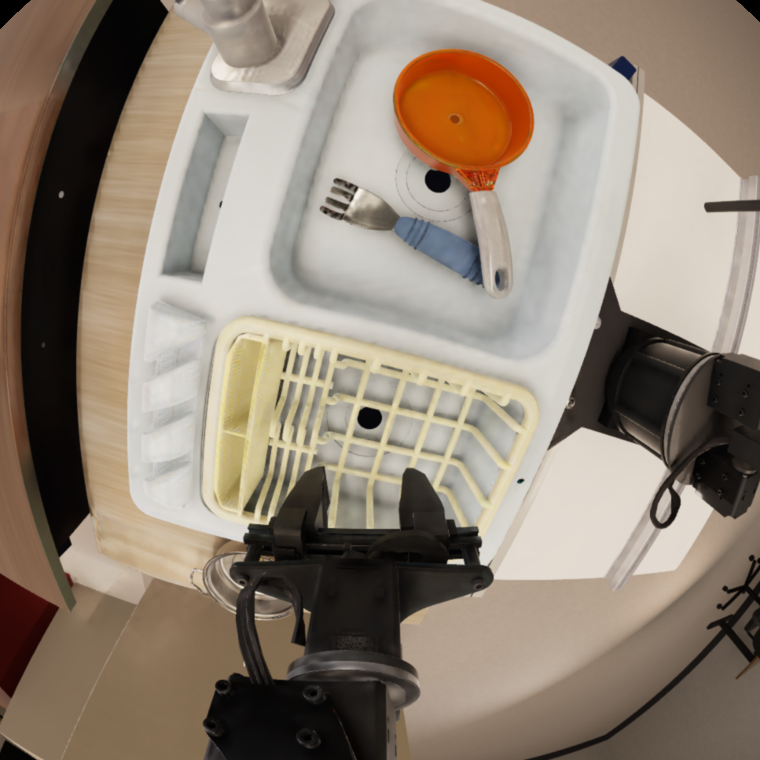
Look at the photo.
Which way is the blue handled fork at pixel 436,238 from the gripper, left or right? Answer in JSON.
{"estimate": "right"}
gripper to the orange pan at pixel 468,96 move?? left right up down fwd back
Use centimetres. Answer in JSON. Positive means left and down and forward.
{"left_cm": -6.7, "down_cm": -23.7, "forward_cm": 9.0}
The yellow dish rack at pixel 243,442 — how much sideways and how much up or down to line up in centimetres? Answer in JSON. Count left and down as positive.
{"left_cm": 8.4, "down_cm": -0.1}
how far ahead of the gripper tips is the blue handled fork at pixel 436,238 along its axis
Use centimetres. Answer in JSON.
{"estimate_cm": 7.8}
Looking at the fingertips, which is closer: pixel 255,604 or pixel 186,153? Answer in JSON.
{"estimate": "pixel 186,153"}
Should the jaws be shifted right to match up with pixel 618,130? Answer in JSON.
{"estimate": true}
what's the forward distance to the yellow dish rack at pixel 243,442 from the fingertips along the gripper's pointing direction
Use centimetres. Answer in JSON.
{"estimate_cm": 4.7}
